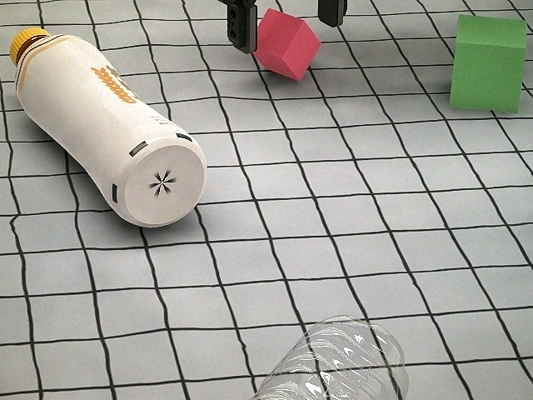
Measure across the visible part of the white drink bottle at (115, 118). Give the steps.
Physical size ≈ 5.7 cm
Opposite edges: (75, 159), (138, 96)
Size in pixels = √((138 - 75)² + (159 - 96)²) = 89 px
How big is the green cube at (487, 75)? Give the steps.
Physical size ≈ 6.9 cm
Opposite edges: (484, 109), (494, 17)
Size in pixels = √((494 - 484)² + (109 - 17)²) = 93 px
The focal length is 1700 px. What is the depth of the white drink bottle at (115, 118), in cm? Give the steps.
Distance = focal length · physical size / size in pixels = 1700 · 5.7 / 89 = 108.9 cm
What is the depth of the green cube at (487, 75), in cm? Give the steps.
Distance = focal length · physical size / size in pixels = 1700 · 6.9 / 93 = 126.1 cm
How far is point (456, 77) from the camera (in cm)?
121.2
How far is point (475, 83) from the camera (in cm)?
121.2
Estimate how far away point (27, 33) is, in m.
1.187
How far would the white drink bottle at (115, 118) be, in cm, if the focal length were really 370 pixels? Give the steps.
Distance = focal length · physical size / size in pixels = 370 · 5.7 / 89 = 23.7 cm
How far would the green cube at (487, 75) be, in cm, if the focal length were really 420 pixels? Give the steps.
Distance = focal length · physical size / size in pixels = 420 · 6.9 / 93 = 31.2 cm
